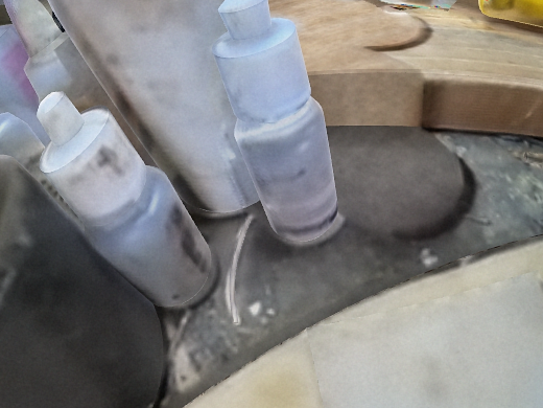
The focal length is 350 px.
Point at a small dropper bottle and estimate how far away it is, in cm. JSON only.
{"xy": [147, 241], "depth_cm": 7.6}
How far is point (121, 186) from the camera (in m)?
0.07
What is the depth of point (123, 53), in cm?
6.2
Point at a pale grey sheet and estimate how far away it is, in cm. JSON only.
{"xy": [461, 385], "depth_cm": 6.5}
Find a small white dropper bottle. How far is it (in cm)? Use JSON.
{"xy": [304, 162], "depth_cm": 7.8}
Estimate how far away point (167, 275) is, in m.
0.09
